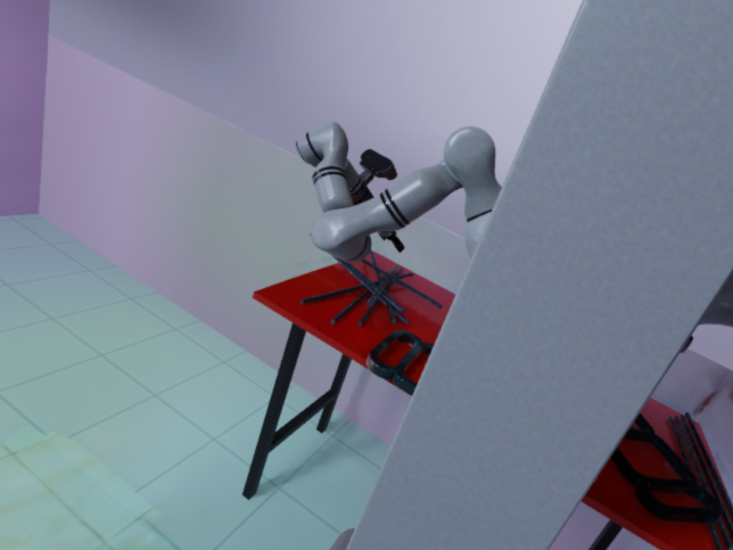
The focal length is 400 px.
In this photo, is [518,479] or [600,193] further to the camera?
[518,479]

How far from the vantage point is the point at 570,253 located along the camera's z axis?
36.8 cm

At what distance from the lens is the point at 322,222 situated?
2.214ft

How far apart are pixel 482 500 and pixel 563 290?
0.283m

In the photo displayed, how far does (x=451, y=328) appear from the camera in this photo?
452mm

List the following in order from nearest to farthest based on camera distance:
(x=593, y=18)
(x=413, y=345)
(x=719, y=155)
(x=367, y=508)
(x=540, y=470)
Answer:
(x=719, y=155)
(x=593, y=18)
(x=540, y=470)
(x=367, y=508)
(x=413, y=345)

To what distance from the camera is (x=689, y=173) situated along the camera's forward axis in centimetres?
30.2

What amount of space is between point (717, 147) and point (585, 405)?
27.5 cm

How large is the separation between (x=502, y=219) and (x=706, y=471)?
94.4 centimetres

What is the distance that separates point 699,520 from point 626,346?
0.635m

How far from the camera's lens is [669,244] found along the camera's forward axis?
321 mm

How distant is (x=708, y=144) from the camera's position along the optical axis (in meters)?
0.290

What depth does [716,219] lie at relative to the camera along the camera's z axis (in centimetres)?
29.8

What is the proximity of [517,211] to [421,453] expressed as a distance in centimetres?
32.5

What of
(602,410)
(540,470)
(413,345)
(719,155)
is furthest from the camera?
(413,345)

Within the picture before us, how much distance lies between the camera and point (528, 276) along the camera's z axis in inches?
15.51

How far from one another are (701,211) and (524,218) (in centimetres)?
15.6

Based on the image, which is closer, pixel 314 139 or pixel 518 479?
pixel 518 479

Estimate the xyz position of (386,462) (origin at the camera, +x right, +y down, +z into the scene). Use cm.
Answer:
(3.0, 24.5, 54.3)

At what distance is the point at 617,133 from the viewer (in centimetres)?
32.5

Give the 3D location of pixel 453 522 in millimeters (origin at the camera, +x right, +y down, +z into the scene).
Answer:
(113, 312, 510)

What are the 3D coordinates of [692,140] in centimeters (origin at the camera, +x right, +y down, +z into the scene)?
(27.8, -11.6, 29.6)

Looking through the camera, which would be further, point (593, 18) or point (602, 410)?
point (602, 410)
